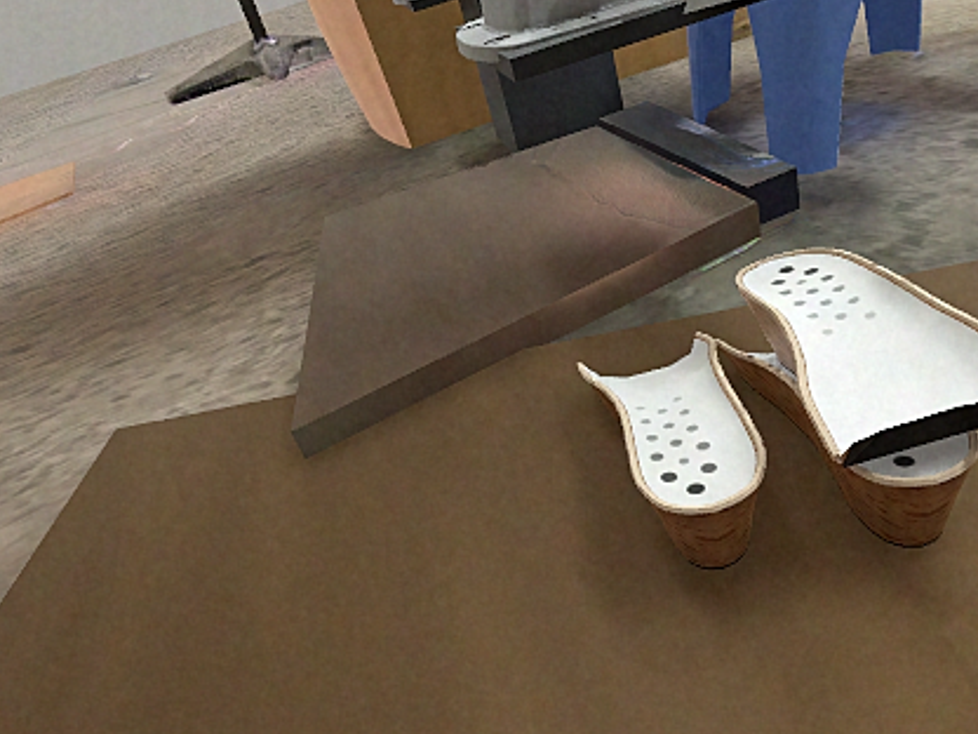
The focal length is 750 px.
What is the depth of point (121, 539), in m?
0.468
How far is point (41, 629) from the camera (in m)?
0.418
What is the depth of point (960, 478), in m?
0.293
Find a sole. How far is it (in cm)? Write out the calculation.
Location: (699, 410)
Edge pixels: (632, 475), (749, 417)
Apparent span = √((749 - 632)² + (475 - 417)²) = 131 px
Real span ≈ 6.1 cm
Depth = focal length · real span / apparent span = 750 · 6.1 / 131 = 34.9 cm
